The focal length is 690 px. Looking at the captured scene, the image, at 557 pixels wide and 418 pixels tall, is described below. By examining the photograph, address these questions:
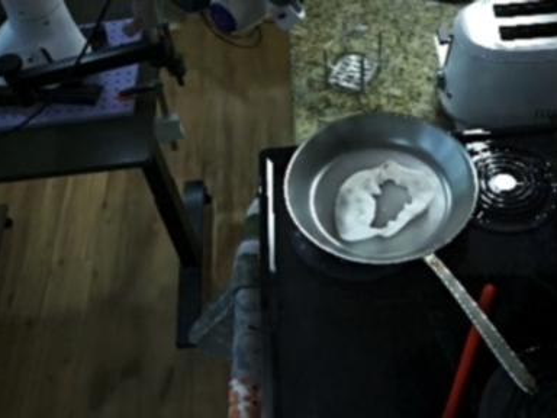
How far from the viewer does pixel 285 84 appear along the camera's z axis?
2697 millimetres

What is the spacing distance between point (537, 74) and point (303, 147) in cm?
41.7

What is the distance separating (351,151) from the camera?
122.5 cm

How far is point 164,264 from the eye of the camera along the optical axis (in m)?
2.268

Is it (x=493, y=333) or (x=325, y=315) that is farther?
(x=325, y=315)

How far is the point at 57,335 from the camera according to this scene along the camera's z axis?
2158 mm

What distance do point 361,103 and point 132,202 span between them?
1.269 m

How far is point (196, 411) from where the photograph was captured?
77.22 inches

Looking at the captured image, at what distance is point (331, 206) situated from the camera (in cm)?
116.1

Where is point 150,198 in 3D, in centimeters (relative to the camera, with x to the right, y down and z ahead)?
(-45.7, -3.9, 244.1)

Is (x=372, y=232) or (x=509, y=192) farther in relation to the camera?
(x=509, y=192)

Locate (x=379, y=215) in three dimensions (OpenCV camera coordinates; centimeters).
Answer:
(16.7, 1.1, 113.9)

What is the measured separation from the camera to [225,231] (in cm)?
231.8

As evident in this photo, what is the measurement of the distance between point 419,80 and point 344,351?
64.2 cm

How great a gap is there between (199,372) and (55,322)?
0.515 m

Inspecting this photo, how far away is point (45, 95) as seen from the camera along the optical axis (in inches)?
56.17

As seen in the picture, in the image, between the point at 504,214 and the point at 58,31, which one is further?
the point at 58,31
